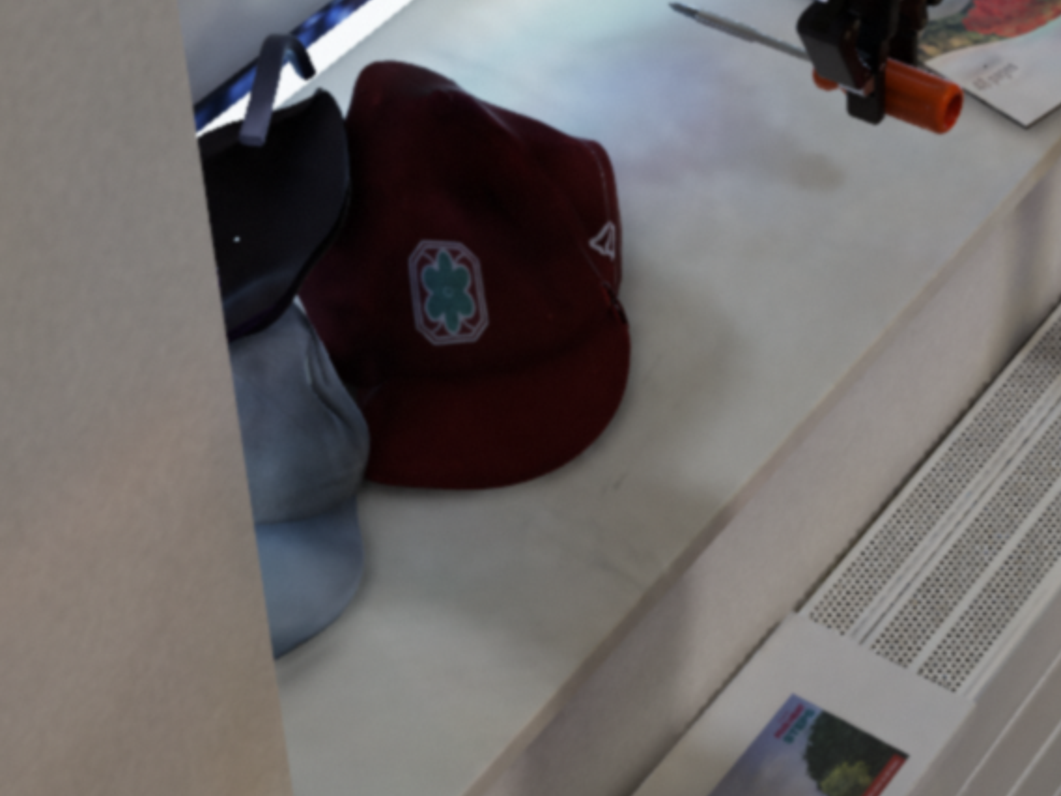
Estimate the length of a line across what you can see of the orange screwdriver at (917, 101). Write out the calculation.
True size ≈ 3.0 cm
Opposite edges: (910, 123), (928, 73)
Size in the image = sqrt((928 - 910)^2 + (123 - 73)^2) = 53 px
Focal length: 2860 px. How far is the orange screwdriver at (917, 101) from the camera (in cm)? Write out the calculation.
Depth = focal length * true size / size in the image = 2860 * 3.0 / 53 = 161.9 cm
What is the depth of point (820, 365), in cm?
155.7
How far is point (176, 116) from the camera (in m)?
0.993
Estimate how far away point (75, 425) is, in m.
1.010
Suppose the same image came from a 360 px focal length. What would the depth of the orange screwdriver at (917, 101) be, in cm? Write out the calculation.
Depth = focal length * true size / size in the image = 360 * 3.0 / 53 = 20.4 cm
